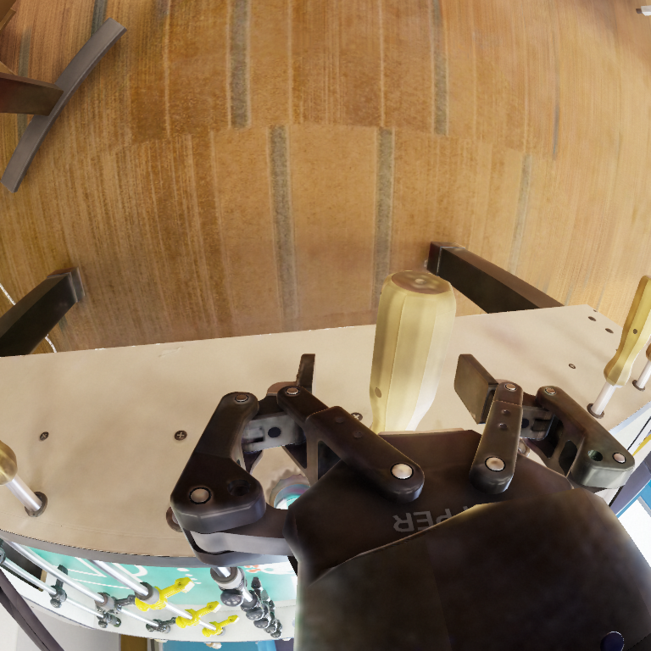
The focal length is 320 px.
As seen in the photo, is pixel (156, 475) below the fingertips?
Yes.

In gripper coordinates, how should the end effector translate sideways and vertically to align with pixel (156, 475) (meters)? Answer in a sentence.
The in-plane displacement from the gripper axis to pixel (156, 475) amounts to 0.176 meters to the left and 0.117 meters down.

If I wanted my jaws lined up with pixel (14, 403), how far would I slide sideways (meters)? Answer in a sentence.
The lateral shift required before the jaws line up with pixel (14, 403) is 0.431 meters to the left.

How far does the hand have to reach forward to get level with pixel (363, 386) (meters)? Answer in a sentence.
In the gripper's forward direction, the gap from the tips to pixel (363, 386) measures 0.145 meters.

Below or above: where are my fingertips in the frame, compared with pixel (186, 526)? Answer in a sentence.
In the frame, the fingertips are above pixel (186, 526).

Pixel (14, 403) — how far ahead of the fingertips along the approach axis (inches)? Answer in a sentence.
Looking down the gripper's axis, the fingertips are behind pixel (14, 403) by 2.1 inches.

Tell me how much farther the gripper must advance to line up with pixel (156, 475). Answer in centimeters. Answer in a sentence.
Along the gripper's pointing direction, pixel (156, 475) lies ahead of the fingertips by 1.2 centimeters.

